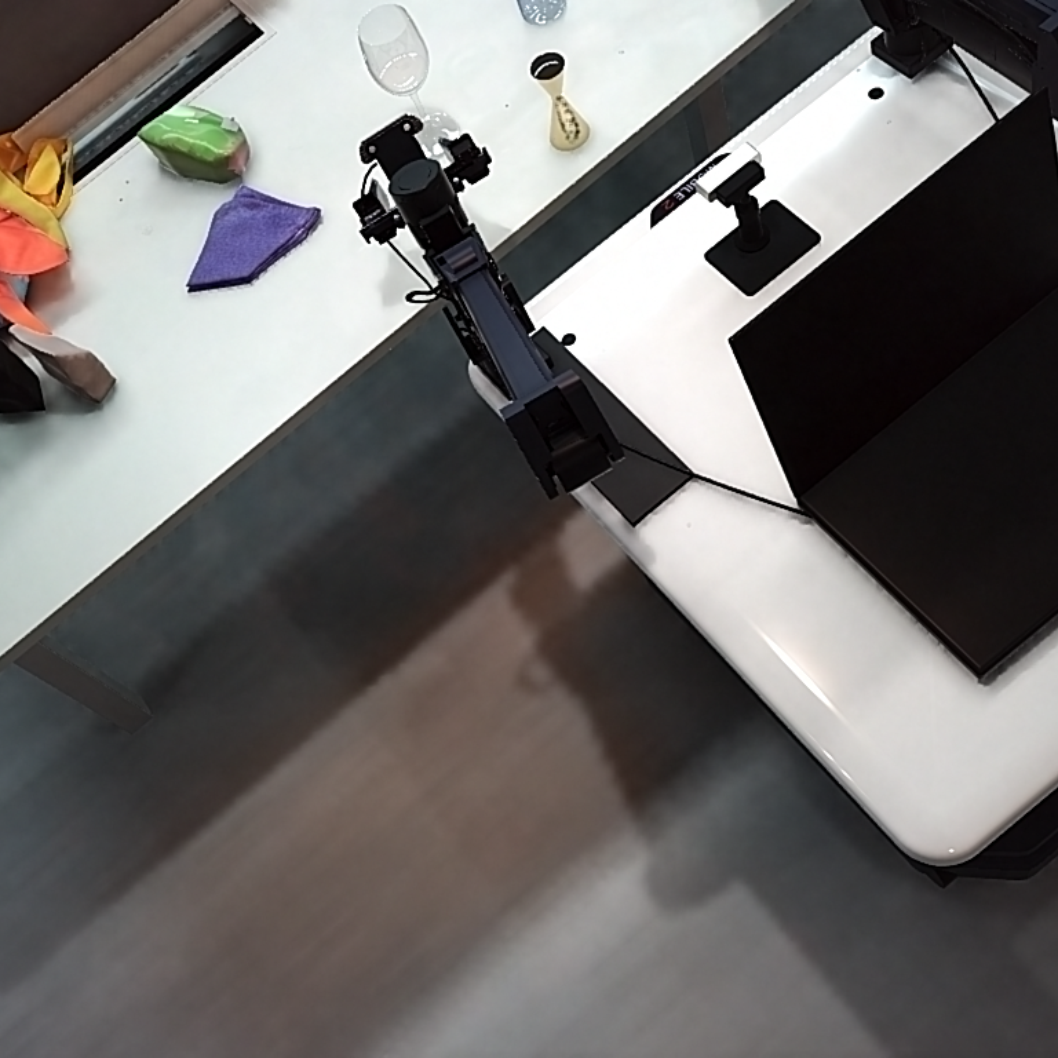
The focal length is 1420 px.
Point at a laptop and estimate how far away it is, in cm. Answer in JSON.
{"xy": [992, 509], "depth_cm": 139.9}
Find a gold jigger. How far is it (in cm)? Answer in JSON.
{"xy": [562, 126], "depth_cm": 174.4}
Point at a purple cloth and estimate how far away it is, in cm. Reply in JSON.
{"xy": [230, 247], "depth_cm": 184.6}
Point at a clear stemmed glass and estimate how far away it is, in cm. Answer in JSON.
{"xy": [408, 64], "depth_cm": 168.6}
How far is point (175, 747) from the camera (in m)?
2.429
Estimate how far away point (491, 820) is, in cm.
221.4
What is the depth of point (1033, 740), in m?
1.317
